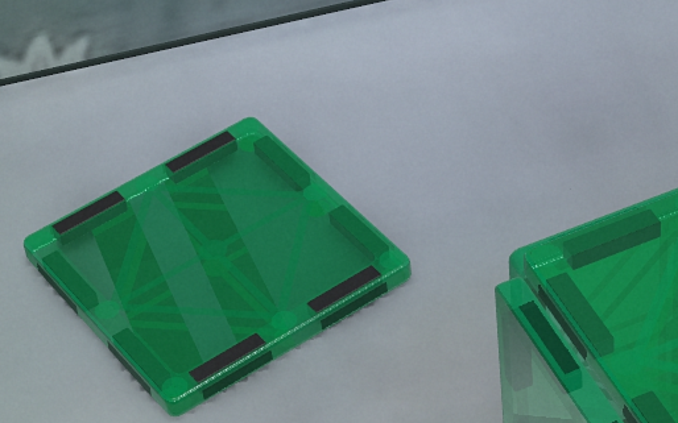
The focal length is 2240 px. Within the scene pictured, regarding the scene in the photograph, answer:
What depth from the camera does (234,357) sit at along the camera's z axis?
550 mm

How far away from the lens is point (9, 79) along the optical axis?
64.3cm

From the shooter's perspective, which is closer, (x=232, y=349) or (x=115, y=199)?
(x=232, y=349)

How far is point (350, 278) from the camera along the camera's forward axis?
565mm

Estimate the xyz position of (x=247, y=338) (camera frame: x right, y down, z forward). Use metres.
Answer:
(-0.023, 0.031, 0.554)

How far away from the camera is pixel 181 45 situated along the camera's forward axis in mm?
648

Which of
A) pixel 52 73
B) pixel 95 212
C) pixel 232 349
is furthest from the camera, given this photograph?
pixel 52 73

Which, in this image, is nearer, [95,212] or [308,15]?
[95,212]

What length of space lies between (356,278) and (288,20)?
114mm

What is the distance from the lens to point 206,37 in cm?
64.9

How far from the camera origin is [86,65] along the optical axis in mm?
645

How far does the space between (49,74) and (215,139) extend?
0.065 m

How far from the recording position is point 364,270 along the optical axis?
567 mm

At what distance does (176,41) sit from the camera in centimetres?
64.8

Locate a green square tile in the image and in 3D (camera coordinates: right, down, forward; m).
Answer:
[261, 244], at (-0.020, 0.008, 0.577)

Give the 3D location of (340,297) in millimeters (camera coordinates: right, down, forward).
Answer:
(0, 21, 561)
